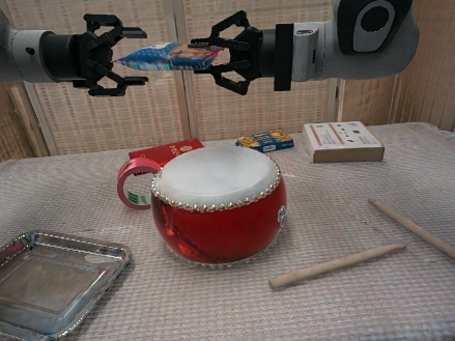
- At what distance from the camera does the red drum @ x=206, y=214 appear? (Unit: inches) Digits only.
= 17.0
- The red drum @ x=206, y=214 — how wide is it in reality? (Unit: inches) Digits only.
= 8.6
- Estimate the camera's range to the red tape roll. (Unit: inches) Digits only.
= 25.3
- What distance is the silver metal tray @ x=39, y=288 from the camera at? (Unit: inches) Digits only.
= 18.7
